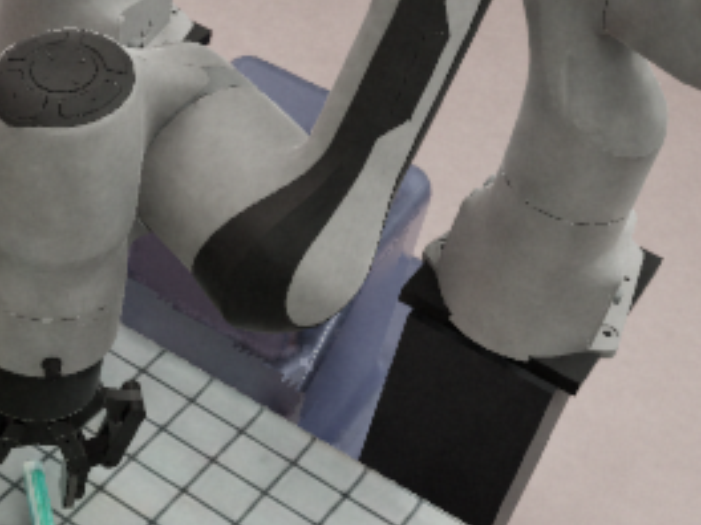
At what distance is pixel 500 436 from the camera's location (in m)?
1.228

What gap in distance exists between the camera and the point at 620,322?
1228mm

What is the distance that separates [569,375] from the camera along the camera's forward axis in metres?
1.171

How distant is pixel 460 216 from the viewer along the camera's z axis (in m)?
1.193

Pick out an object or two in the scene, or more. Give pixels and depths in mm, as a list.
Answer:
- marker [43,518]: 944 mm

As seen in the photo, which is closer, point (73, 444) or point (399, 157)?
point (399, 157)

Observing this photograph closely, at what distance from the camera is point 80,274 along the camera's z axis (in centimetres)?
71.9

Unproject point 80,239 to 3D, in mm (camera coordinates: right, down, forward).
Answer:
(-134, -11, 696)

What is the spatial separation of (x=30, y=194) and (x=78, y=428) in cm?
22.3

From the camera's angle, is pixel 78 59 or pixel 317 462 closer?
pixel 78 59

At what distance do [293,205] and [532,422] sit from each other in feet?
1.871

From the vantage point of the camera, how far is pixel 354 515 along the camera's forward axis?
1.032m

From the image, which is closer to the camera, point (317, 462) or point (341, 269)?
point (341, 269)

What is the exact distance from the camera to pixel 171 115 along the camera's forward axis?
0.729m

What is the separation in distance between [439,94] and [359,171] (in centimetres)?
5.9

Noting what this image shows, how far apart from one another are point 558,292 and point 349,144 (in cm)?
49.9

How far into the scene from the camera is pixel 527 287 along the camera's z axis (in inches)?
45.06

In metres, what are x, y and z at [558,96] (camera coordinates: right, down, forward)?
(0.152, -0.121, 1.048)
